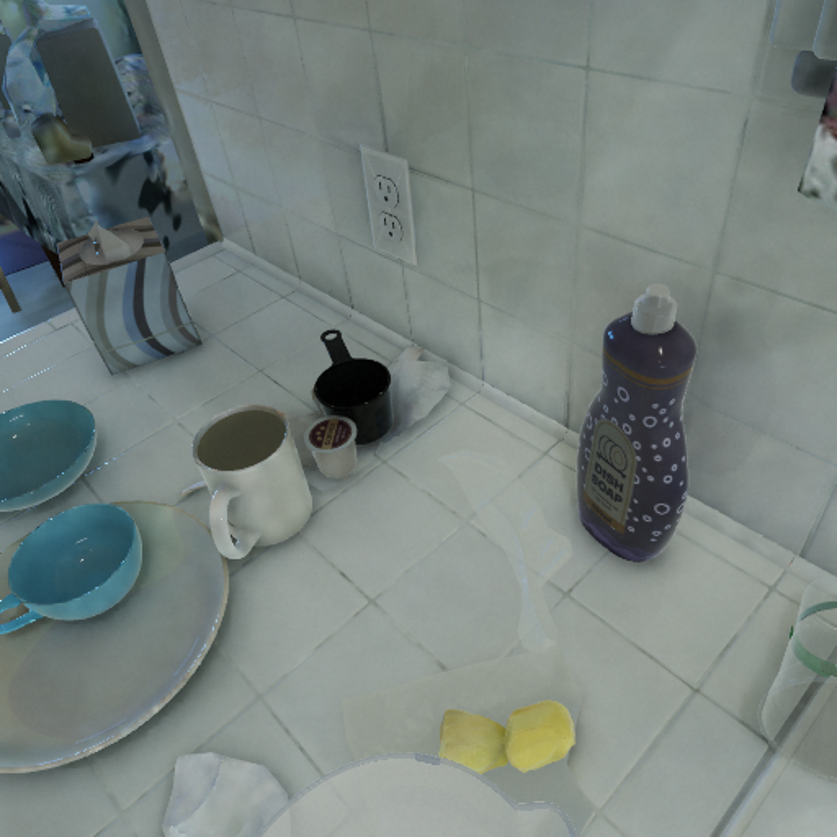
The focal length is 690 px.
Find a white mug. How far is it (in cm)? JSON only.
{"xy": [277, 501], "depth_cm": 58.2}
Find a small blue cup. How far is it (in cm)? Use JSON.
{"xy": [71, 571], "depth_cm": 59.9}
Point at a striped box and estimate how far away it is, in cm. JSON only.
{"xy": [128, 311], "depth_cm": 79.2}
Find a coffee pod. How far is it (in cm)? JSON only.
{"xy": [322, 437], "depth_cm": 64.1}
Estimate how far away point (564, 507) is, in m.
0.613
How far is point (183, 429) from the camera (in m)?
0.747
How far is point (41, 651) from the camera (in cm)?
55.2
